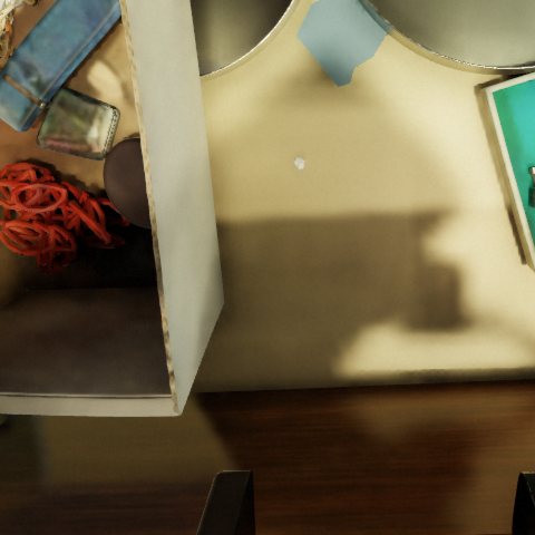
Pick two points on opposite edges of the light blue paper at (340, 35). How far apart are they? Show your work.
True size ≈ 2.8 cm
Edges: (313, 3), (364, 62)
Size in pixels = √((364 - 313)² + (62 - 3)²) = 78 px
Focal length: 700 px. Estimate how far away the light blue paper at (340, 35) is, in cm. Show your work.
Distance = focal length · true size / size in pixels = 700 · 2.8 / 78 = 25.1 cm
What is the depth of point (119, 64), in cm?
25.4
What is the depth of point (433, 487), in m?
0.20
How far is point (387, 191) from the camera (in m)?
0.28
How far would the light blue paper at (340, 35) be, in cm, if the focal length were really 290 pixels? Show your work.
Distance = focal length · true size / size in pixels = 290 · 2.8 / 78 = 10.4 cm
